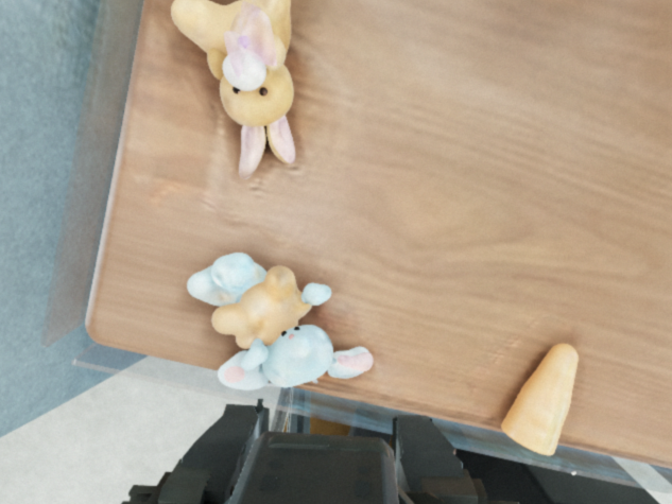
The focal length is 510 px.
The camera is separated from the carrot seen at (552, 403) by 272 mm.
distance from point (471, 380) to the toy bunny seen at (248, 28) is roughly 223 mm
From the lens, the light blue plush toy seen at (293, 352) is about 244 mm away.
